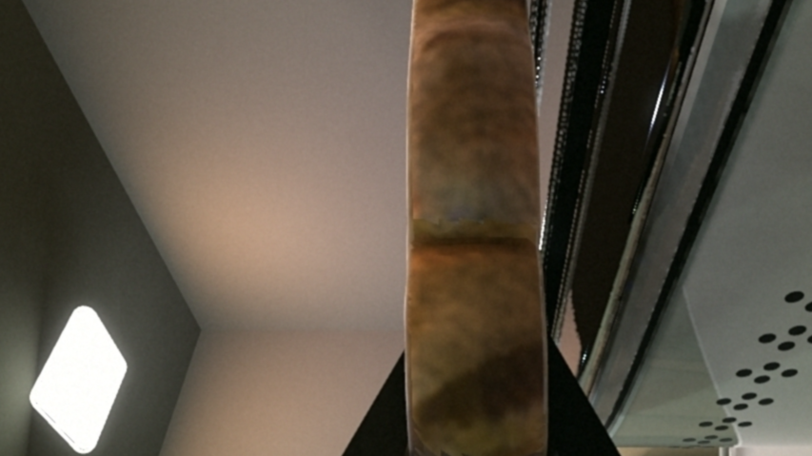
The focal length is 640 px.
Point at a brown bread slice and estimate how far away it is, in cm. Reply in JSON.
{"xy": [460, 192], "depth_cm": 9.2}
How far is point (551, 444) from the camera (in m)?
0.096
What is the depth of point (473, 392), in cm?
8.6
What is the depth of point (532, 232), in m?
0.095
